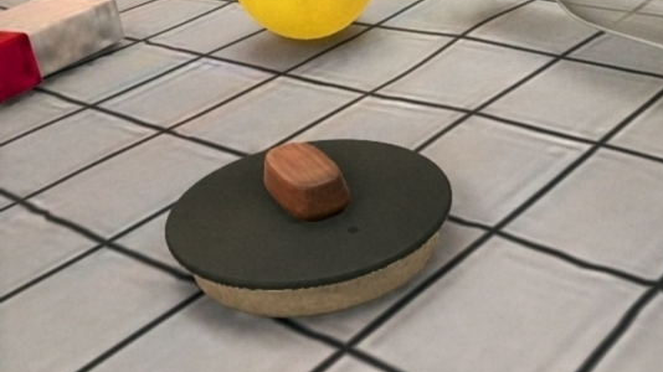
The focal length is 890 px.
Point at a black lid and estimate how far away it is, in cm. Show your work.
Position in the image: (236, 244)
Endpoints: (166, 243), (448, 215)
Size in pixels = √((448 − 166)² + (243 − 215)²) = 283 px
Real size ≈ 5.6 cm
Distance from the camera = focal length × real size / size in pixels = 890 × 5.6 / 283 = 17.6 cm
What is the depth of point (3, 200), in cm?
22.9
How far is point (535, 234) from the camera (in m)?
0.19
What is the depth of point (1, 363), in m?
0.17
